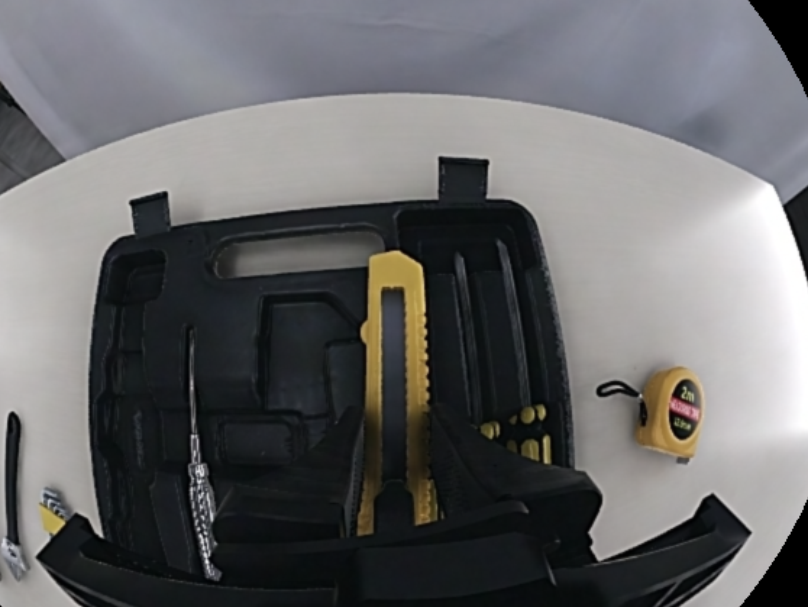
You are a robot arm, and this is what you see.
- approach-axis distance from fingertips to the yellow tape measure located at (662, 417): 1.8 cm.
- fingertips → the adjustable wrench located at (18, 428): 30.9 cm.
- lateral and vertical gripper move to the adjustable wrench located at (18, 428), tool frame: Left: 30.2 cm and down: 6.4 cm.
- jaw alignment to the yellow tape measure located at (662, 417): Right: 16.6 cm and down: 2.8 cm.
